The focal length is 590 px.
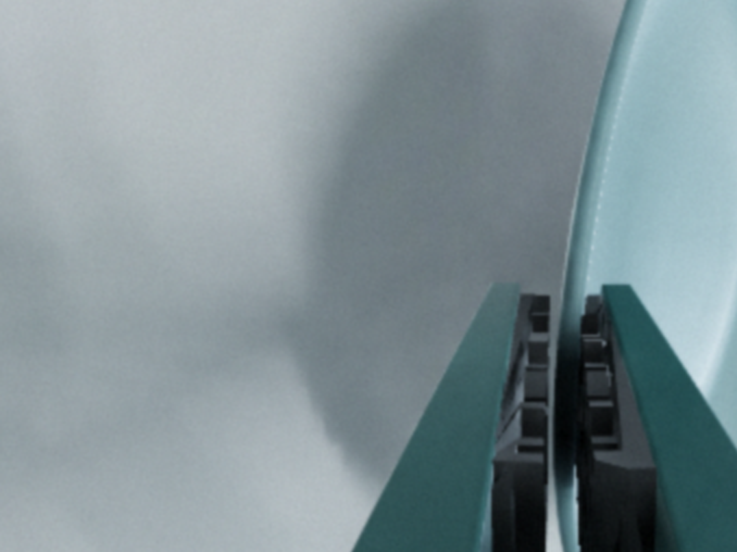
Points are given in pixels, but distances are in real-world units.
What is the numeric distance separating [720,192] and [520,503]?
13.9 centimetres

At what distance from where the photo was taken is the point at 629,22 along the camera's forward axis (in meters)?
0.06

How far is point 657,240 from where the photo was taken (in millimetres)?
111

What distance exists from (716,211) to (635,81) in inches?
2.81

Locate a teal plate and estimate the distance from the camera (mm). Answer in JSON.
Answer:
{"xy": [711, 187], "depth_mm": 134}

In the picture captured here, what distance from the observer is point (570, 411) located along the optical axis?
0.07 m

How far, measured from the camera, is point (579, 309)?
6.3cm

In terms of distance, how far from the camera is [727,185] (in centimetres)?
14.3

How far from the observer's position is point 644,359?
0.166 ft

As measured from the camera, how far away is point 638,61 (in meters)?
0.09

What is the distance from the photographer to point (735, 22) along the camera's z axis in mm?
126

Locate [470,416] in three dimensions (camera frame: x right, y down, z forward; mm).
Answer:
(8, 11, 45)

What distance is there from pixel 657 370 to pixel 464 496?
0.080 feet

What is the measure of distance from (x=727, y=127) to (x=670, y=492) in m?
0.14

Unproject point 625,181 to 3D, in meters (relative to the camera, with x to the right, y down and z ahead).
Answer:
(0.045, -0.017, 0.095)
